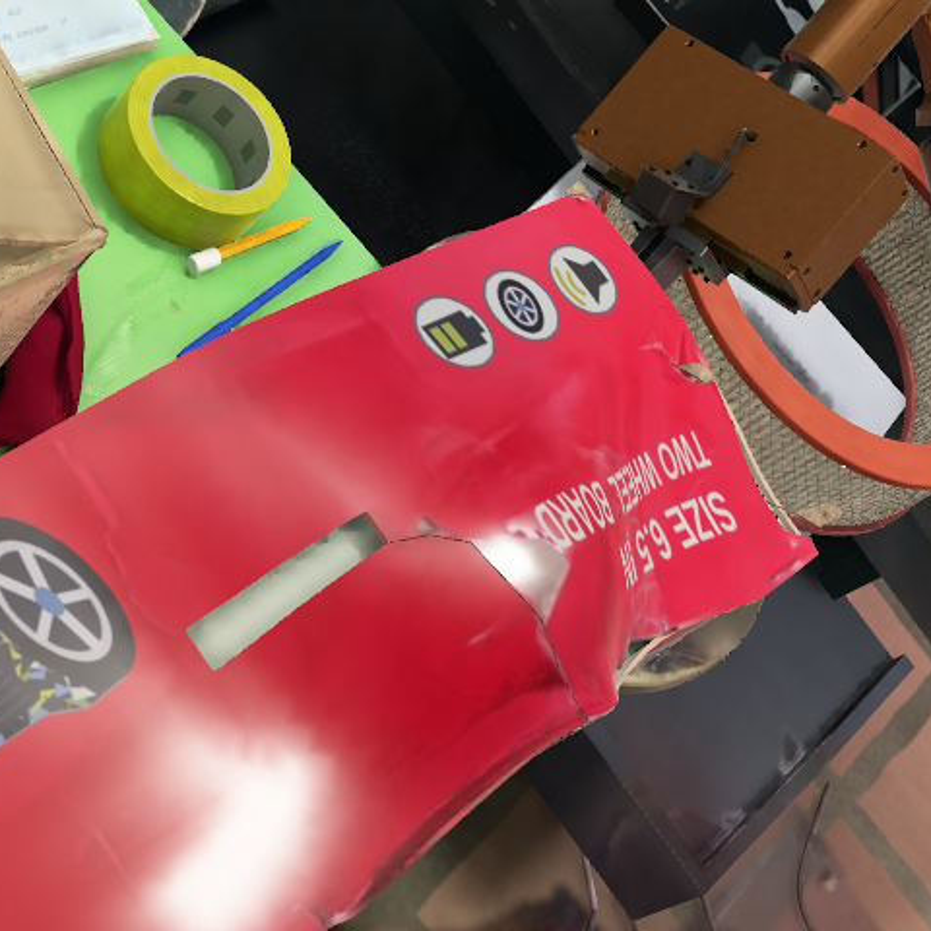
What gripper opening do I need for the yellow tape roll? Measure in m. 0.106 meters
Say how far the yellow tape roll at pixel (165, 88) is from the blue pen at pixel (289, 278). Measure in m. I'd say 0.135 meters.
